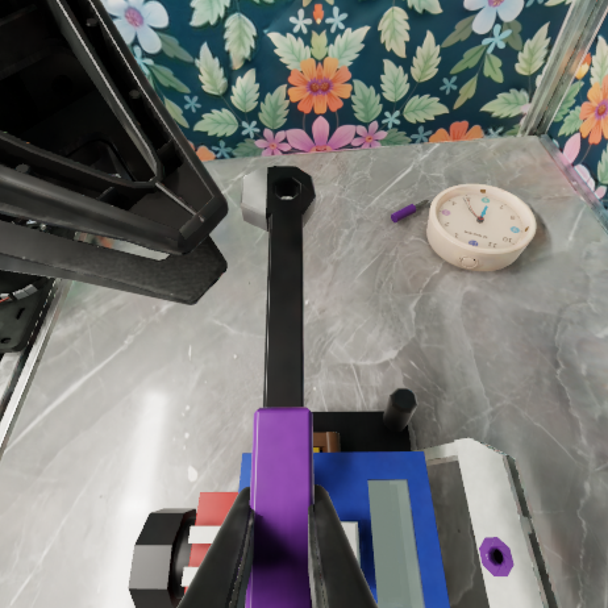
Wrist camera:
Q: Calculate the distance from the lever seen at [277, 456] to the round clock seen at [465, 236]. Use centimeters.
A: roughly 43.6 cm
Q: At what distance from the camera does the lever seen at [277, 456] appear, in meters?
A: roughly 0.083 m
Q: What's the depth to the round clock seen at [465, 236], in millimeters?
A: roughly 456 mm
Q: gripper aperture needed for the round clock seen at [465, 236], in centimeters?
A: roughly 12.0 cm
